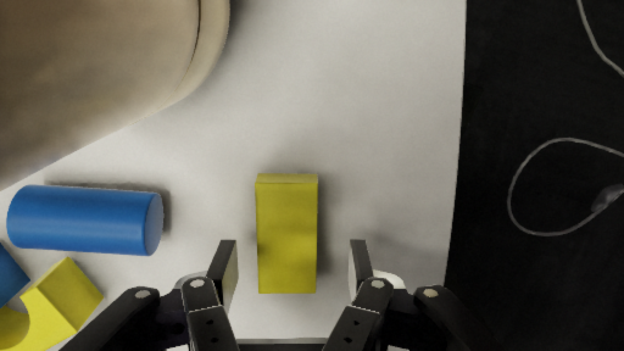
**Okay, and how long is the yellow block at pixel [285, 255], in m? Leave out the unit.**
0.062

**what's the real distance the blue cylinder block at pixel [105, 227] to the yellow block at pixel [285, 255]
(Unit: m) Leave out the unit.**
0.083

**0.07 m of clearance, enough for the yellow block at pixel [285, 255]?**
Yes.

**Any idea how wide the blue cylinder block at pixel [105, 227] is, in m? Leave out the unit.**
0.029

